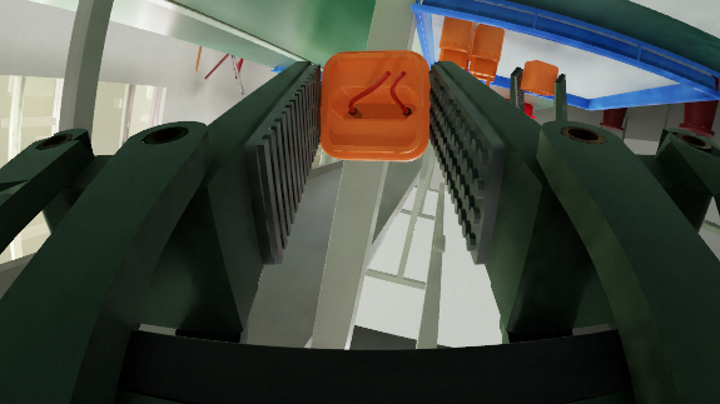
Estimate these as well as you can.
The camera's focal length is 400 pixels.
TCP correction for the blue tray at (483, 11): Right by 10.6cm and up by 1.9cm.
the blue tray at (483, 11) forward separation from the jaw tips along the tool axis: 27.2cm.
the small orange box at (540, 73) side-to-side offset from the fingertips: Right by 17.9cm.
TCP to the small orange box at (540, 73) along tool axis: 28.8cm.
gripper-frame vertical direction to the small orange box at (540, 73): Down.
